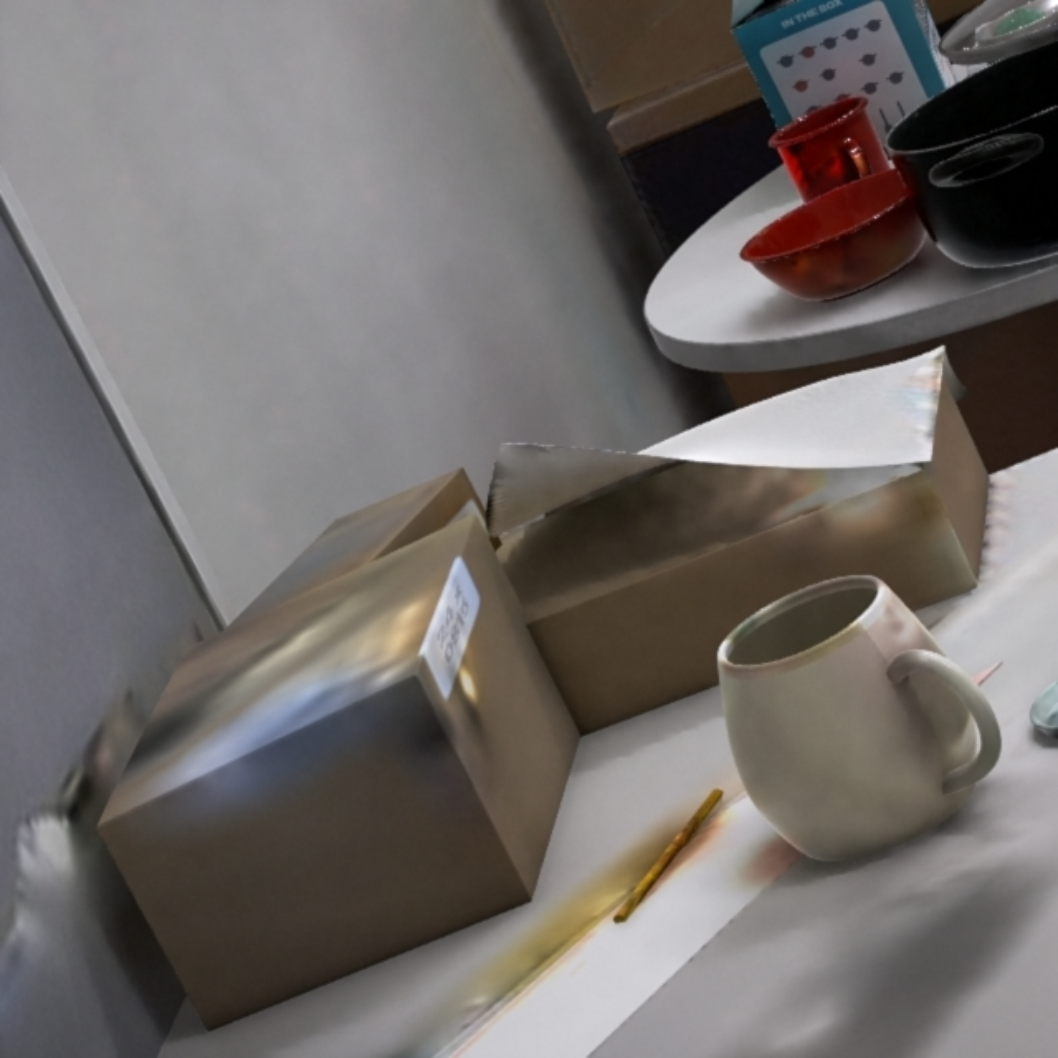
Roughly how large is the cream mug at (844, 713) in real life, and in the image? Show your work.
Actual span ≈ 13.9 cm
Edge pixels: (771, 603), (924, 832)
Span in pixels = sqrt((924 - 771)^2 + (832 - 603)^2) = 275 px
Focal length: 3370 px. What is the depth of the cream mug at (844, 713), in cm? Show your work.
Depth = focal length * actual span / span in pixels = 3370 * 13.9 / 275 = 170.3 cm
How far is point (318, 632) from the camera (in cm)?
184.2
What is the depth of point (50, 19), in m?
2.371
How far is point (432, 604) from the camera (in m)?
1.787
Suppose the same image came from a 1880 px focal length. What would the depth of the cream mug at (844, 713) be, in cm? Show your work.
Depth = focal length * actual span / span in pixels = 1880 * 13.9 / 275 = 95.0 cm
